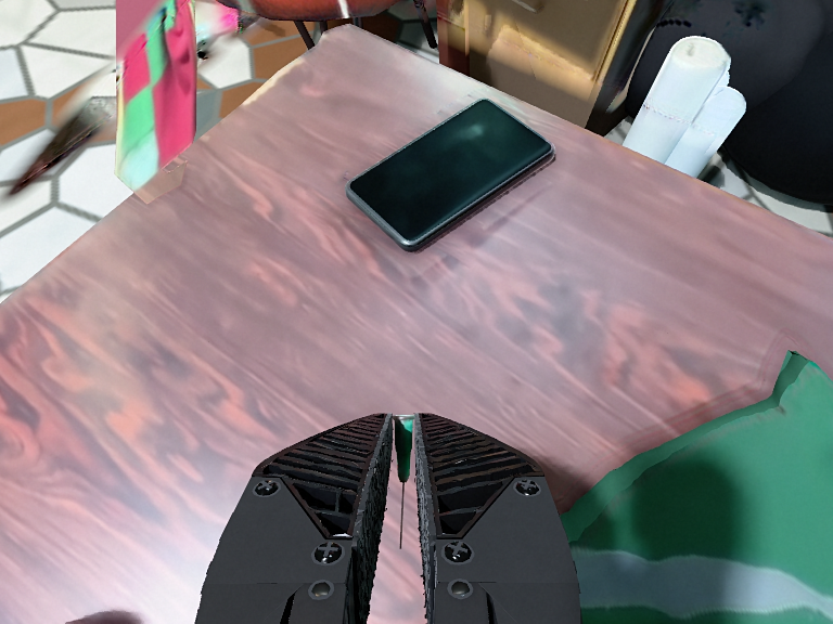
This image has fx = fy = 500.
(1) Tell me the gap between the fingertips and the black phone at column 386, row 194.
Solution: approx. 24 cm
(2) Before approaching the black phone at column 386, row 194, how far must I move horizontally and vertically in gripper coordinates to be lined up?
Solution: left by 2 cm and up by 6 cm
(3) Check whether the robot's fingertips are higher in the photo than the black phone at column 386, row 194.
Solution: no
